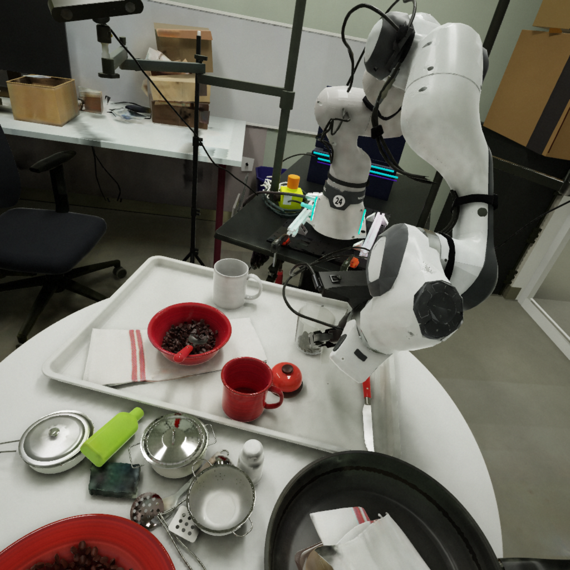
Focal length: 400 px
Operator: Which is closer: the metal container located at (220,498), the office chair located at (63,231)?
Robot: the metal container
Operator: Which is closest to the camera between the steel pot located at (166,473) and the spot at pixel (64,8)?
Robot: the steel pot located at (166,473)
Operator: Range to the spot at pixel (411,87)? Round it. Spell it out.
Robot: fifty-nine centimetres
